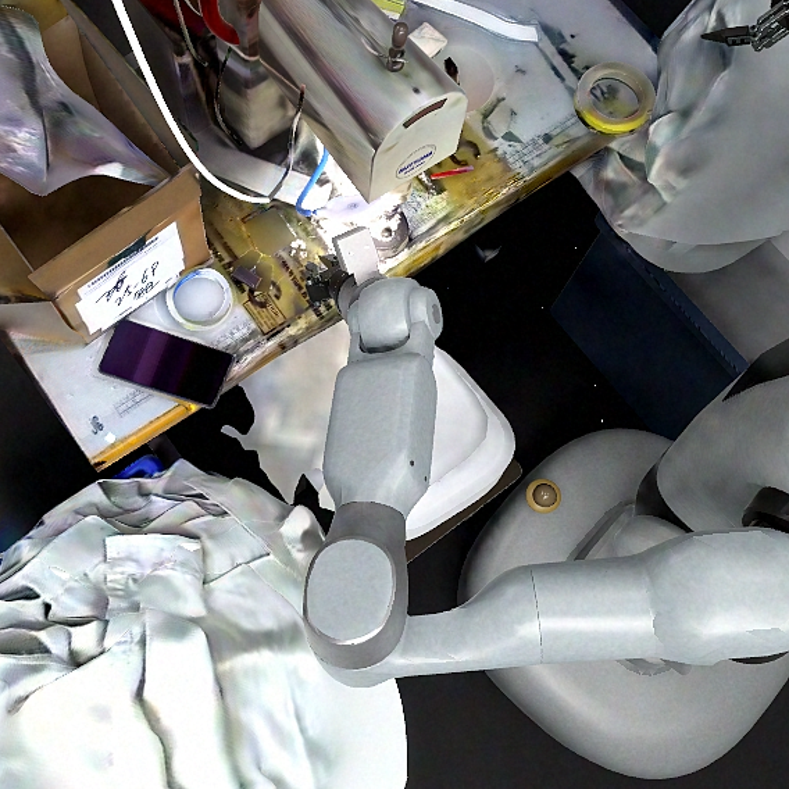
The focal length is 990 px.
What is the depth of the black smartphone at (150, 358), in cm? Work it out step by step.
Physical span: about 16.9 cm
Edges: (107, 344), (224, 383)
Span in the image = sqrt((224 - 107)^2 + (383 - 344)^2) = 123 px
Depth = focal length * physical span / span in the image = 990 * 16.9 / 123 = 136.0 cm
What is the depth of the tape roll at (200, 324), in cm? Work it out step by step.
Physical span: about 9.0 cm
Edges: (166, 298), (231, 298)
Span in the image = 231 - 166 = 65 px
Depth = focal length * physical span / span in the image = 990 * 9.0 / 65 = 137.1 cm
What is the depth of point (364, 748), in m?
1.37
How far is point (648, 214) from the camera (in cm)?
133.3
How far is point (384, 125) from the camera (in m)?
1.04
